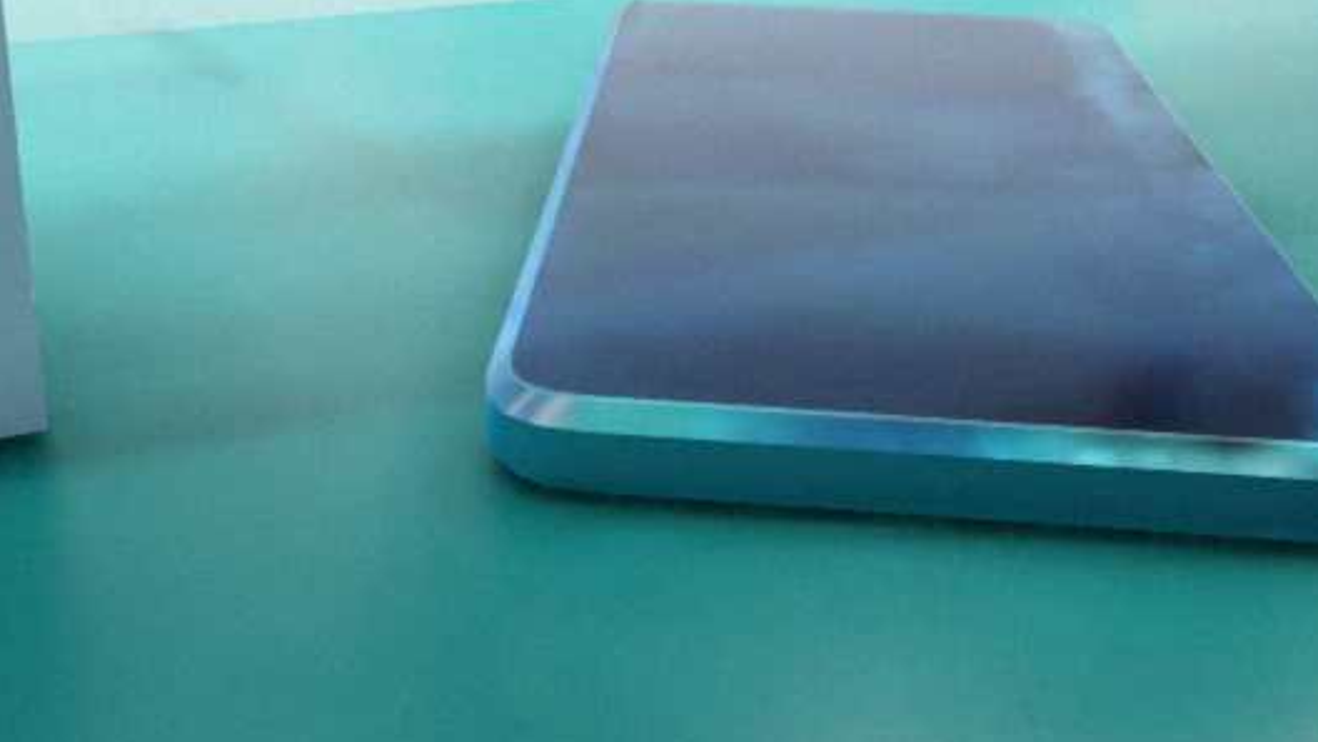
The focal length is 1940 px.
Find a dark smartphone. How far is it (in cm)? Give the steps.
Pixel: (952, 271)
Endpoints: (534, 235), (1309, 288)
Size in pixels = √((1309 − 534)² + (288 − 235)²) = 777 px
Real size ≈ 7.9 cm
Depth = focal length × real size ÷ size in pixels = 1940 × 7.9 ÷ 777 = 19.7 cm
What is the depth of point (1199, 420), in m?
0.16
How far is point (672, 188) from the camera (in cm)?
22.2
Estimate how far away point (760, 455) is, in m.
0.16
